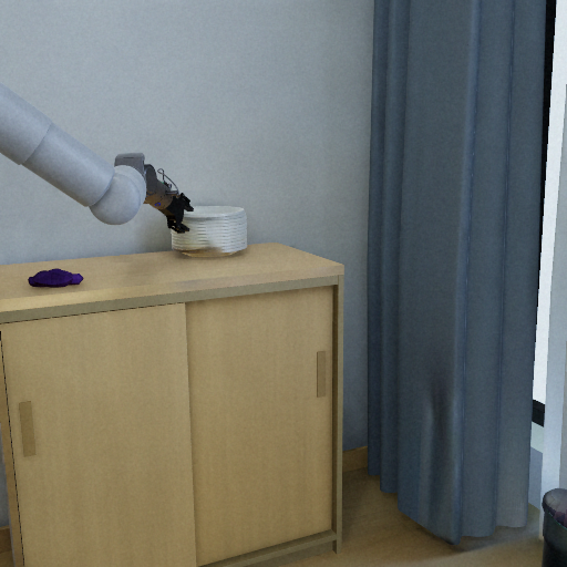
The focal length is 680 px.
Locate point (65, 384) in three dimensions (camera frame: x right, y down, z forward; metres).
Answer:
(-0.457, 0.213, 1.436)

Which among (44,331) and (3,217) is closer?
(44,331)

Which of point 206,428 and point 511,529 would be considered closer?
point 206,428

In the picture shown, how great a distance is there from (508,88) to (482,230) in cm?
34.7

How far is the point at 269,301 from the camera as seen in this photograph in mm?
1624

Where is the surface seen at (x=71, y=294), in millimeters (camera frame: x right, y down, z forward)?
(-434, 22, 1401)

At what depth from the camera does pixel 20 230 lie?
173.1cm

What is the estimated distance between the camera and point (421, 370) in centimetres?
184.4

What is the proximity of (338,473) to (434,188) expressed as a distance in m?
0.772

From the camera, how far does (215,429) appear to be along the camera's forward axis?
1.627 meters

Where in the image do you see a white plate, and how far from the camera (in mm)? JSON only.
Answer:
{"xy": [202, 210], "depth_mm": 1880}

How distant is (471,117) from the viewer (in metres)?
1.613

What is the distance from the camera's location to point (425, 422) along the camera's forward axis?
1854mm

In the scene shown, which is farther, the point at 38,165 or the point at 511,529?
the point at 511,529

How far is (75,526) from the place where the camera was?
150.5 centimetres

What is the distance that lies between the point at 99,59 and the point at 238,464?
107.4 cm

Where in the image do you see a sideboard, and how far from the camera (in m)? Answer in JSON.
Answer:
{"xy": [115, 460], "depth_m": 1.515}

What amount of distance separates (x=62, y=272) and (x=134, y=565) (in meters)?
0.698

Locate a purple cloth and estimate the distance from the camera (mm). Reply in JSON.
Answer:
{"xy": [57, 278], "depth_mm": 1438}

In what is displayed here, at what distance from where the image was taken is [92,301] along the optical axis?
142.2cm
